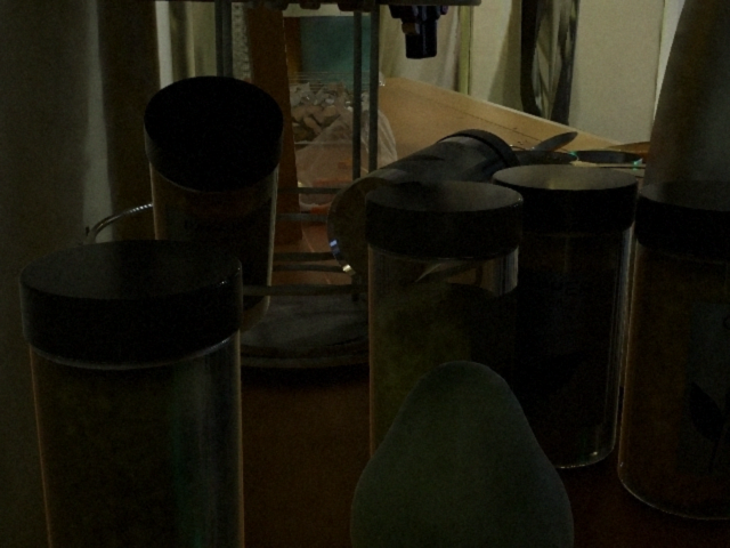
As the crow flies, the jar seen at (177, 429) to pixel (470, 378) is 6.3 centimetres.
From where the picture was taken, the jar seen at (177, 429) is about 17.1 centimetres away.
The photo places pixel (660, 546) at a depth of 24.0 centimetres.
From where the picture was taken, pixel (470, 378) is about 18.9 centimetres away.
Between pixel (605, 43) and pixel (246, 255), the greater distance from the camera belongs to pixel (605, 43).
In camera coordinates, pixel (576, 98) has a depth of 268.0 centimetres.
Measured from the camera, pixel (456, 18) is 247.5 centimetres away.
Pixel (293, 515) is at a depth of 25.6 centimetres.
